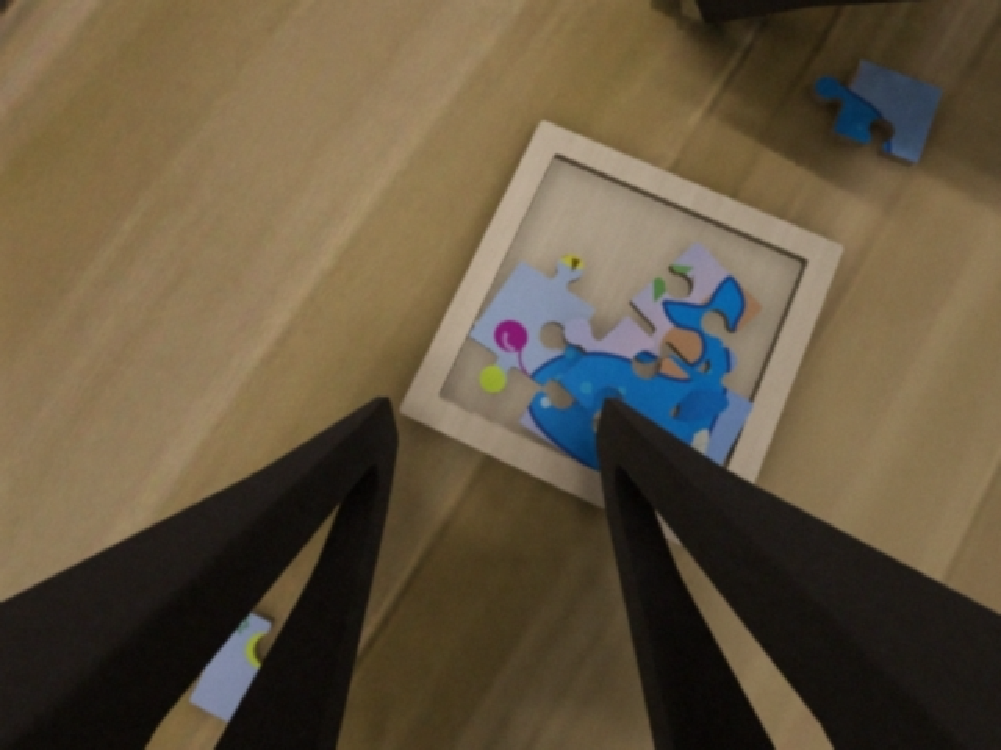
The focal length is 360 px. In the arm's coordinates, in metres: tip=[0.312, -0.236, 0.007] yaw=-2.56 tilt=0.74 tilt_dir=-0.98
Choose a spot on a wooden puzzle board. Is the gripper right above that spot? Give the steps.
Wooden puzzle board: at (529, 225)
Spot straight below the gripper: (498, 416)
Gap right in the image ≈ 0.011 m
Gap up in the image ≈ 0.064 m
Image right, in the arm's axes = (cos(yaw), sin(yaw)) = (cos(-2.56), sin(-2.56)) = (-0.836, -0.549)
Image up, in the arm's axes = (-sin(yaw), cos(yaw)) = (0.549, -0.836)
Move = gap right × image right + gap up × image up = 0.011 × (-0.836, -0.549) + 0.064 × (0.549, -0.836) = (0.026, -0.060) m
New position = tip + move = (0.312, -0.236) + (0.026, -0.060) = (0.338, -0.296) m
Distance to move = √(0.026² + (-0.060)²) = 0.065 m
Lined up (within 0.02 m)? 0.065 ≥ 0.02, so no
